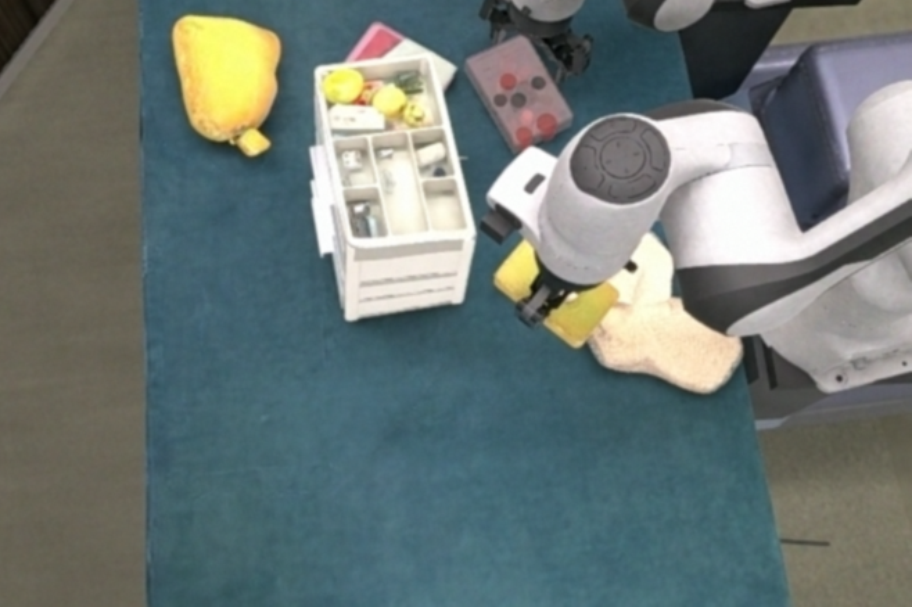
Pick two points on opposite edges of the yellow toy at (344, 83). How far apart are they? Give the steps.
Actual size ≈ 4.1 cm
Edges: (328, 100), (356, 72)
Size in pixels = √((356 − 328)² + (100 − 72)²) = 40 px
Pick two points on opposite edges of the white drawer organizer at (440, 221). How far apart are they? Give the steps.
Actual size ≈ 16.2 cm
Edges: (313, 196), (462, 175)
Size in pixels = √((462 − 313)² + (196 − 175)²) = 150 px
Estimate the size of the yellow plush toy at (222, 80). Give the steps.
Actual size ≈ 15.5 cm
Edges: (218, 141), (228, 18)
Size in pixels = √((228 − 218)² + (141 − 18)²) = 123 px
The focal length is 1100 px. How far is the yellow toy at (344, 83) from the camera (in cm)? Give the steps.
Distance = focal length × actual size / size in pixels = 1100 × 4.1 / 40 = 112.8 cm
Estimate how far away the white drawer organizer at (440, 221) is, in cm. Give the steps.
Distance = focal length × actual size / size in pixels = 1100 × 16.2 / 150 = 118.8 cm
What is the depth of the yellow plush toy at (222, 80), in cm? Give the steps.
Distance = focal length × actual size / size in pixels = 1100 × 15.5 / 123 = 138.6 cm
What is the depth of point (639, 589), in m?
1.194
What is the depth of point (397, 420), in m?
1.258
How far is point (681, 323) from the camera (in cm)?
126.2
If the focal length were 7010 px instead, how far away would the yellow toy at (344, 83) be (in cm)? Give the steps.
Distance = focal length × actual size / size in pixels = 7010 × 4.1 / 40 = 718.5 cm
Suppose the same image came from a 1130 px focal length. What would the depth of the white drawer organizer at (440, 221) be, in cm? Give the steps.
Distance = focal length × actual size / size in pixels = 1130 × 16.2 / 150 = 122.0 cm
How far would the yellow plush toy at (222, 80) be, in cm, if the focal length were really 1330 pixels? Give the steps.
Distance = focal length × actual size / size in pixels = 1330 × 15.5 / 123 = 167.6 cm
